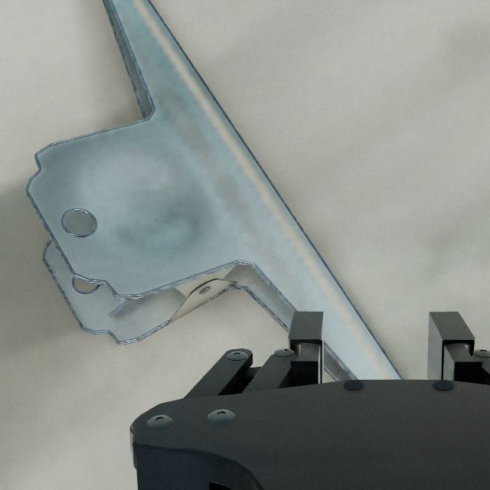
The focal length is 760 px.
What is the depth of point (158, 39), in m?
0.26
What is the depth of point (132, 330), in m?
0.24
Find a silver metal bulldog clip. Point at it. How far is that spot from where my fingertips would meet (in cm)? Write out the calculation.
Where the fingertips would meet: pixel (375, 348), depth: about 18.9 cm
Silver metal bulldog clip: pixel (190, 171), depth: about 23.4 cm
Ahead = object depth - fingertip depth = 23.4 - 18.9 = 4.5 cm
Right of the fingertips: about -5.4 cm
Down from the fingertips: about -4.8 cm
Total distance = sqrt(ahead^2 + right^2 + down^2) = sqrt(4.5^2 + (-5.4)^2 + (-4.8)^2) = 8.5 cm
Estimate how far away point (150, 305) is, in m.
0.24
